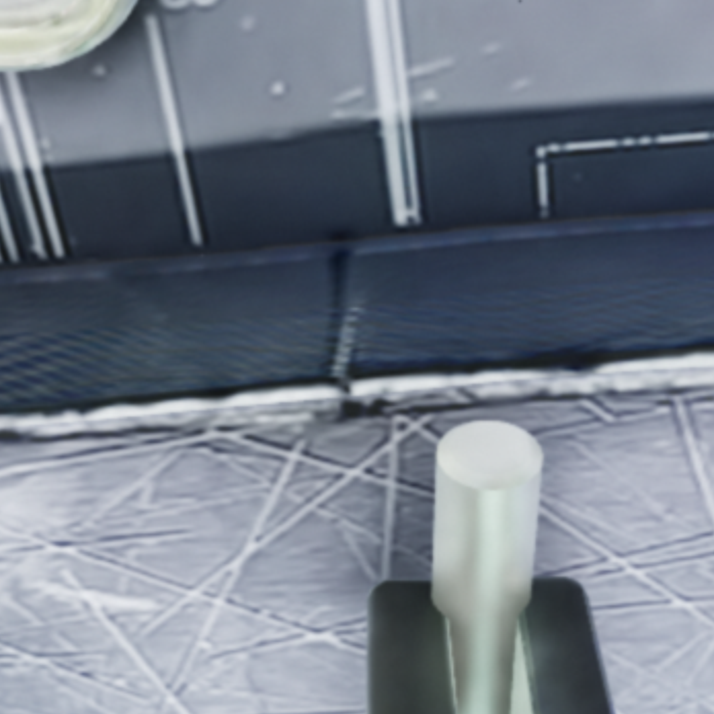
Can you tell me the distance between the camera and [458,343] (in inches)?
5.20

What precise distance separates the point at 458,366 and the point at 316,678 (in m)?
0.040

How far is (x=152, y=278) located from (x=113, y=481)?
2.5 cm

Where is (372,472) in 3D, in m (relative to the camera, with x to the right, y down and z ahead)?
(0.001, 0.010, 0.134)

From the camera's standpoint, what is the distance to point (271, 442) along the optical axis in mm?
132

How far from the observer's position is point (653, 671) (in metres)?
0.148

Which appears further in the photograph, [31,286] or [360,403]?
[31,286]

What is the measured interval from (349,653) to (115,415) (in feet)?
0.115

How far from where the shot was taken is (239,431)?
13.2 centimetres

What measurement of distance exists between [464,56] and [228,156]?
0.081 ft

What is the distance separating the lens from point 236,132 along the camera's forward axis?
0.145 meters

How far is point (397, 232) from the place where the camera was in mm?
150

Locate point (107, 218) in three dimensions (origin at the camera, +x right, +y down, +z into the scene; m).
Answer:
(-0.024, -0.014, 0.151)

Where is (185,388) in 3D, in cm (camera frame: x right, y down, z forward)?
(-1.5, 0.3, 13.1)

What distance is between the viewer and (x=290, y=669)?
0.491 ft

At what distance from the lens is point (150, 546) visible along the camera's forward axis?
0.140 m

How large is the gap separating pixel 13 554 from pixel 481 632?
0.153 feet

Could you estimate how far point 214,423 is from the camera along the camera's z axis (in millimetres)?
131
